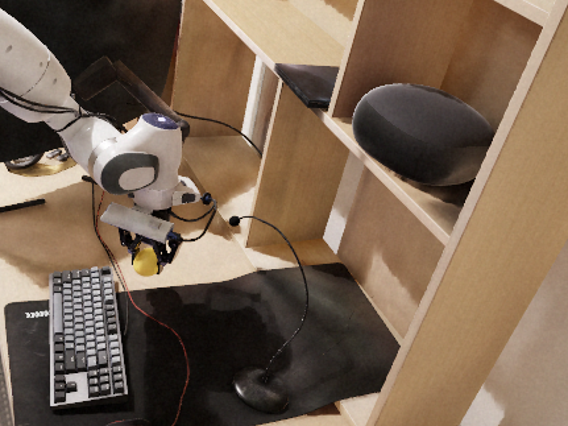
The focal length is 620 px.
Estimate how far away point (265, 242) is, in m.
1.584
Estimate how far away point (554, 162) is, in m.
0.892
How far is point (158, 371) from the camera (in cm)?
122.0
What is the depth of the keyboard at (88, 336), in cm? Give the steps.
Actual size ≈ 13.0 cm
Endpoints: (50, 340), (119, 333)
Apparent size = √((119 - 50)² + (340 - 333)²) = 69 px
Distance from the camera = focal length · actual size / apparent size = 620 · 13.0 / 69 = 116.8 cm
